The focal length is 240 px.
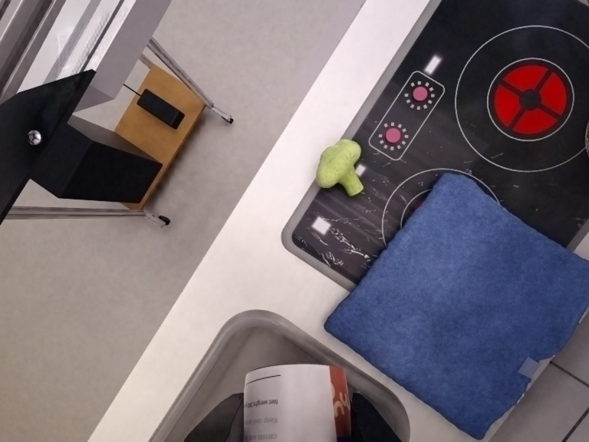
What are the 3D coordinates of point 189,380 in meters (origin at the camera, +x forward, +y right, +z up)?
(0.206, -0.087, -0.134)

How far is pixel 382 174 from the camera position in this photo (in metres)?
0.187

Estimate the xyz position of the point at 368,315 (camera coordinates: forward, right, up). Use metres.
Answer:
(0.177, 0.055, -0.070)

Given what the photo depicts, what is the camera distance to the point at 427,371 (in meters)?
0.177

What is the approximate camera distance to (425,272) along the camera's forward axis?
17.0 cm

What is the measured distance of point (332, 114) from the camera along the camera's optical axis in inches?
7.63

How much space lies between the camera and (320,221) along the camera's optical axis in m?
0.193

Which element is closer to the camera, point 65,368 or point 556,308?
point 556,308

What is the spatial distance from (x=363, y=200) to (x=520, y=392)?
0.596 ft

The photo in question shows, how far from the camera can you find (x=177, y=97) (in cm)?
82.2

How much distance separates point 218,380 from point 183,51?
1.077 meters

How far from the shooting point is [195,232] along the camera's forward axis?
921mm

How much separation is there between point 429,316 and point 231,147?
2.841 feet

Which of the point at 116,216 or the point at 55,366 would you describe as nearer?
the point at 116,216

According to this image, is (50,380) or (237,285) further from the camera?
(50,380)

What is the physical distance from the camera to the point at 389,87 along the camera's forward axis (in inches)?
7.28

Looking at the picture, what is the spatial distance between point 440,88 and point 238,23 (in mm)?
985
